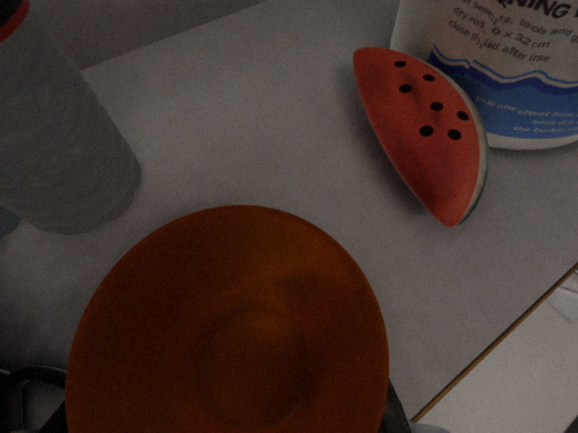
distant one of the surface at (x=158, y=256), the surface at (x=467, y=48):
the surface at (x=467, y=48)
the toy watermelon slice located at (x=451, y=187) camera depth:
15.1 centimeters
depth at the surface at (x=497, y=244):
18.3 centimeters
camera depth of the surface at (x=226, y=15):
28.2 centimeters
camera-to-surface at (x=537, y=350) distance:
64.5 centimeters
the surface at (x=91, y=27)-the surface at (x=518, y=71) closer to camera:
the surface at (x=518, y=71)
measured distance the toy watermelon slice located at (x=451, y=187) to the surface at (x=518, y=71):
7.7 centimeters
